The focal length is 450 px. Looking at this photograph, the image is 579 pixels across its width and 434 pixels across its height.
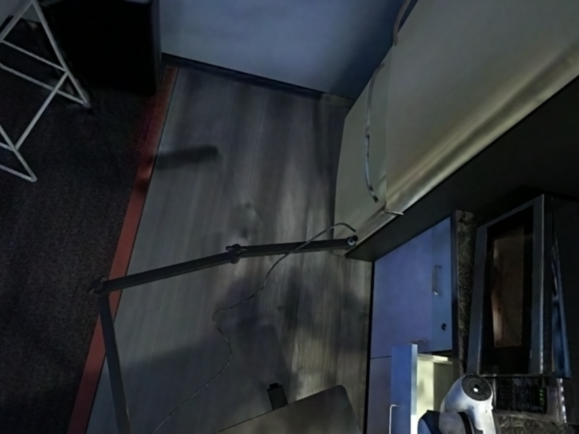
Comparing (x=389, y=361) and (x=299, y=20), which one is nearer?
(x=389, y=361)

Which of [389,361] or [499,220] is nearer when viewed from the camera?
[499,220]

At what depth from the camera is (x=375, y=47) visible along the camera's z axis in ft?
7.143

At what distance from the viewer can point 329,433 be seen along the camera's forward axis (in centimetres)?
131.5

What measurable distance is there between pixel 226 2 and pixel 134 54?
0.486 meters

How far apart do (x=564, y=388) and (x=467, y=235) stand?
60.5cm

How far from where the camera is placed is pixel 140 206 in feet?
7.203

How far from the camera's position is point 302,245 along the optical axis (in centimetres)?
95.8

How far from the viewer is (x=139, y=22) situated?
187.6 cm

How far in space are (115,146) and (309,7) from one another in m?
1.157

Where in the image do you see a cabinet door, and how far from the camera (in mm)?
(399, 295), 1944 mm

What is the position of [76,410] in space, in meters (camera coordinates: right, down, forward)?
(-0.871, 0.793, 1.856)

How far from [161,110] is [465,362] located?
1886mm

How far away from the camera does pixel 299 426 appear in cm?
130.5

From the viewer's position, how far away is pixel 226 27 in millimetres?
2176

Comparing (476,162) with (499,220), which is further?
(499,220)

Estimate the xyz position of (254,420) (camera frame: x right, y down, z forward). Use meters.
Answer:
(-0.099, 0.584, 1.287)

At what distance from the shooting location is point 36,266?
2008mm
